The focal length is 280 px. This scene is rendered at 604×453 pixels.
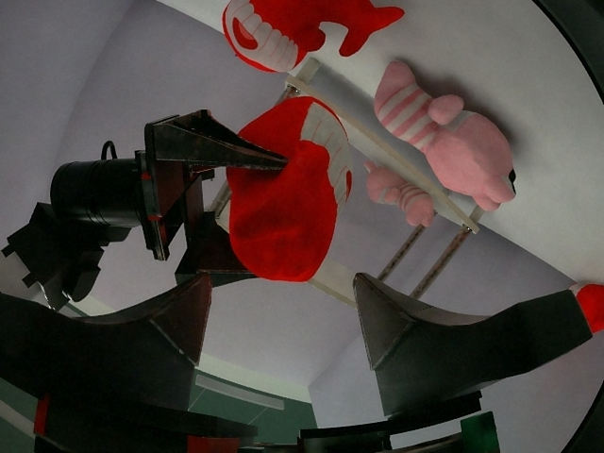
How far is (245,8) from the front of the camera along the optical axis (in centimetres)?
19.6

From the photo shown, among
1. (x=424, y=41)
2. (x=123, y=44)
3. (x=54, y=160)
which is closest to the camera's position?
(x=424, y=41)

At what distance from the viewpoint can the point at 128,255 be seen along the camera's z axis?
0.72 m

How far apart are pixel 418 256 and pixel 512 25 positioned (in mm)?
866

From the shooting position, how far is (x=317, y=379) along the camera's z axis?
1.03 m

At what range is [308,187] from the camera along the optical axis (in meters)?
0.09

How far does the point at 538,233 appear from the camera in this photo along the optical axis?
383 millimetres

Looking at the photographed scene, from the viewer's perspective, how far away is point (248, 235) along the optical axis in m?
0.08

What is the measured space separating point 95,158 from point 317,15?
2.392 ft

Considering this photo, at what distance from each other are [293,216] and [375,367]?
8.5cm

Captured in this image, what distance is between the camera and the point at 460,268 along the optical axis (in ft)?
2.45

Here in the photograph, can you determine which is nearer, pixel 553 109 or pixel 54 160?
pixel 553 109

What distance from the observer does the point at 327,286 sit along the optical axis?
0.54 m

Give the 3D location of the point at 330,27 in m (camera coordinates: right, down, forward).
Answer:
(0.035, -0.244, 0.277)

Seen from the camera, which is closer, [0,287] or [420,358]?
[420,358]

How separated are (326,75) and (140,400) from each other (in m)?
0.54

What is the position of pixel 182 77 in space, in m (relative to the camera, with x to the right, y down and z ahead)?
(-0.302, -0.376, 0.582)
